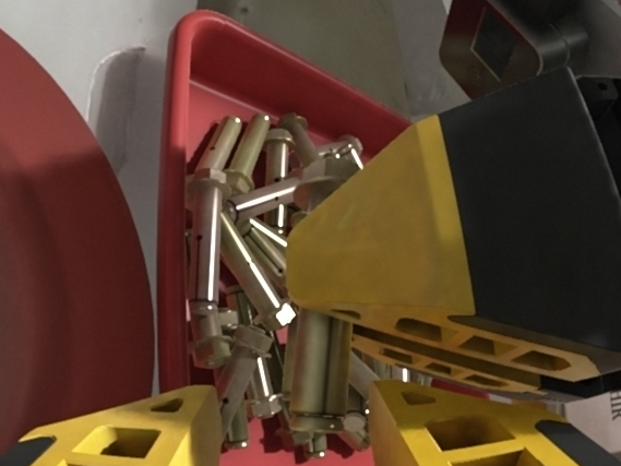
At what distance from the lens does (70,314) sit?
0.142 m

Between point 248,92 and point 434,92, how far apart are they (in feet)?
1.237

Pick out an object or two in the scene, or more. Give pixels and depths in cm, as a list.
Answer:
- metal bolt [327,347]: 9.2 cm

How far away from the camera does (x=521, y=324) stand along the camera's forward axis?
0.066 m

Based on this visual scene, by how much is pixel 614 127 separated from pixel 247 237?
158 millimetres

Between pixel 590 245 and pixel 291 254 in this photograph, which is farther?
pixel 291 254

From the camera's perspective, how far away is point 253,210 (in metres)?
0.216

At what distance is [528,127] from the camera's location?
8.0cm

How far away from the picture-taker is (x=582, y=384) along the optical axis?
0.101m

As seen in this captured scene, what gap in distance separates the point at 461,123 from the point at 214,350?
12.9cm

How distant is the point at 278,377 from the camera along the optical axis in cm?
21.1

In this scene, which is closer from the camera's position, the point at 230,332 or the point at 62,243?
the point at 62,243

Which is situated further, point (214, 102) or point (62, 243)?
point (214, 102)

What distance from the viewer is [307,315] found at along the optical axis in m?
0.096

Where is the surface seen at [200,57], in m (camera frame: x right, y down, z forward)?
(-0.056, -0.089, 0.231)

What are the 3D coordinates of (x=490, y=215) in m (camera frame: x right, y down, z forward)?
(0.029, -0.003, 0.074)

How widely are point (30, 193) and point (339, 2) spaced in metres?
0.351

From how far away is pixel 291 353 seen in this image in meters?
0.207
